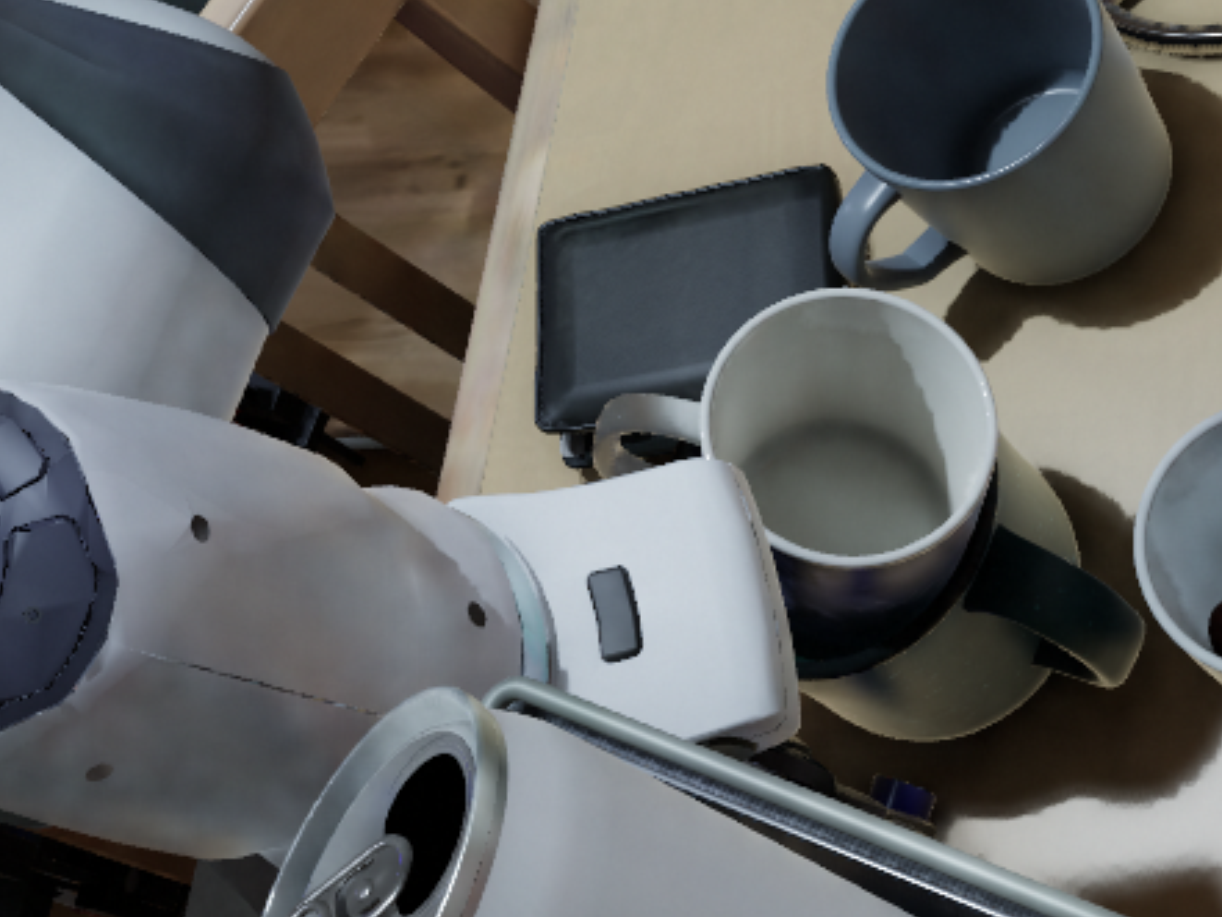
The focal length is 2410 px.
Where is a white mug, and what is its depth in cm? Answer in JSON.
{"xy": [1190, 541], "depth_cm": 66.5}
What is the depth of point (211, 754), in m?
0.45
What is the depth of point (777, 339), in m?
0.65
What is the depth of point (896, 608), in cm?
64.9
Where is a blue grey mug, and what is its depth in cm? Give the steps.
Pixel: (1010, 29)
Edges: (831, 115), (1152, 100)
Size in pixels = √((1152 − 831)² + (115 − 100)²) = 321 px
Real size ≈ 9.9 cm
Depth = focal length × real size ÷ size in pixels = 2410 × 9.9 ÷ 321 = 74.3 cm
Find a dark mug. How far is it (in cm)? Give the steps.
Pixel: (1010, 641)
Edges: (897, 739), (1074, 540)
Size in pixels = √((1074 − 897)² + (739 − 540)²) = 266 px
Real size ≈ 7.9 cm
Depth = focal length × real size ÷ size in pixels = 2410 × 7.9 ÷ 266 = 71.6 cm
